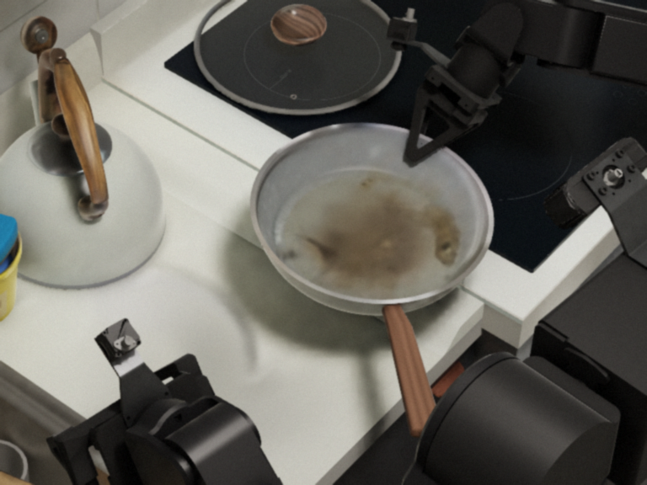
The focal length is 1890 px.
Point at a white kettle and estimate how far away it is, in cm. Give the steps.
Position in the image: (57, 229)
Edges: (4, 152), (145, 152)
Size in pixels = 145 - 4 = 141 px
Physical size: about 15.1 cm
Distance from the camera = focal length * physical size / size in pixels = 1890 * 15.1 / 141 = 202.4 cm
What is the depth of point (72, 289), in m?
2.02
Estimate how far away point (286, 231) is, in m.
1.96
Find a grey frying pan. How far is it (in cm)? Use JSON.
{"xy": [387, 262], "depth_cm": 194.7}
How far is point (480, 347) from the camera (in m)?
2.09
